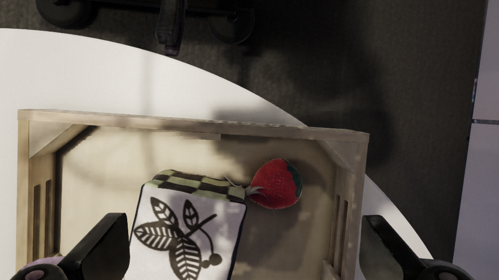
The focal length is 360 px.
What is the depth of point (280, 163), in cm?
31.6
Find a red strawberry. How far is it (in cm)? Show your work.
Location: (276, 180)
Opposite edges: (266, 208), (289, 162)
Size in pixels = √((289 - 266)² + (208 - 162)²) = 51 px
Real size ≈ 4.6 cm
Depth = focal length · real size / size in pixels = 360 · 4.6 / 51 = 32.5 cm
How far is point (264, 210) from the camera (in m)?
0.350
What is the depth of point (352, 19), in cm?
108.9
